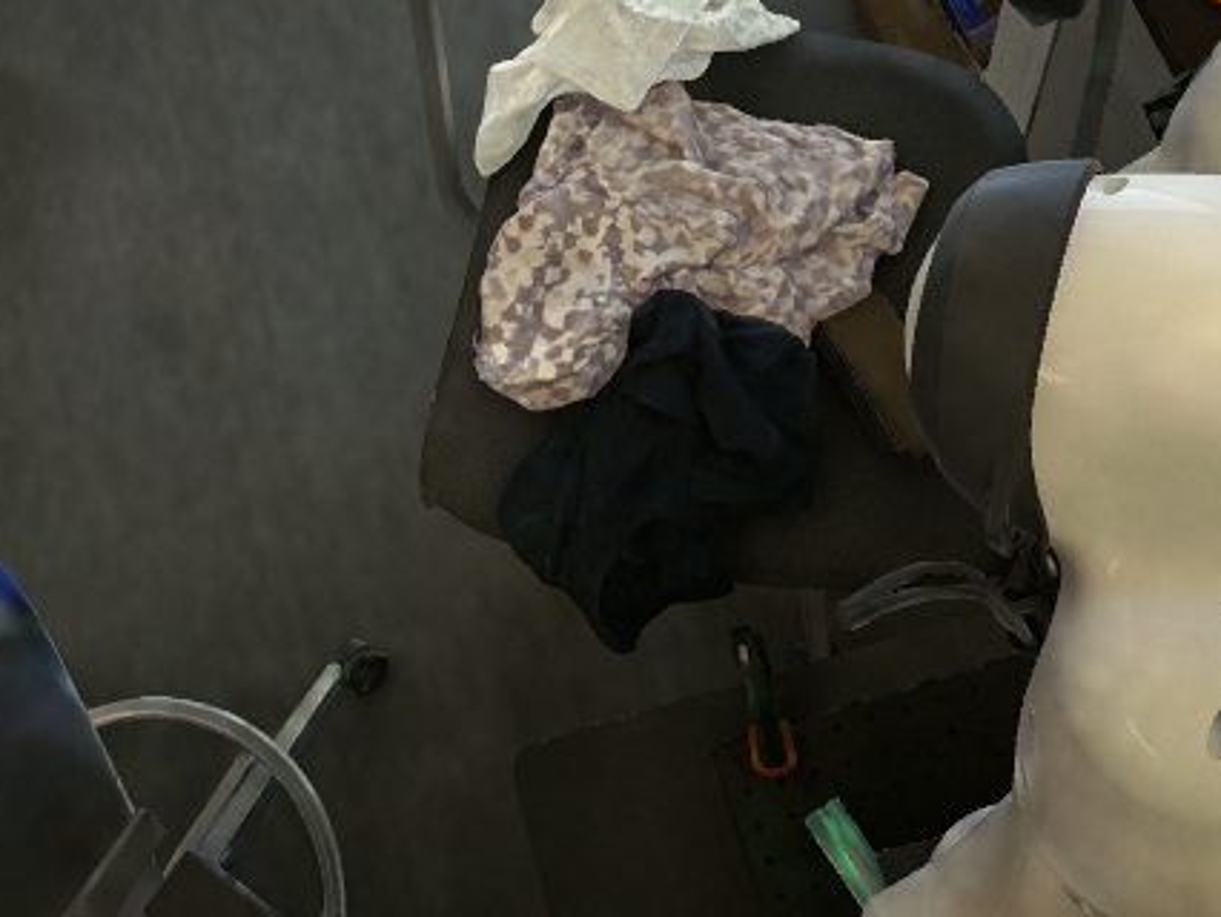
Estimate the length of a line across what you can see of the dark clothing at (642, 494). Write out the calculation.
True size ~ 28.1 cm
Endpoints: (557, 586), (793, 333)
Size in the image = sqrt((793 - 557)**2 + (586 - 333)**2) = 346 px
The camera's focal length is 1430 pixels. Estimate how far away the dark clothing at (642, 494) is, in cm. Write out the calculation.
Depth = focal length * true size / size in the image = 1430 * 28.1 / 346 = 116.1 cm
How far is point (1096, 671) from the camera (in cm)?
40.7
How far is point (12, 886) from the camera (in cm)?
112.6
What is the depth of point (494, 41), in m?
2.195
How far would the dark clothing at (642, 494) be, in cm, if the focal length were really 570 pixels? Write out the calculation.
Depth = focal length * true size / size in the image = 570 * 28.1 / 346 = 46.3 cm
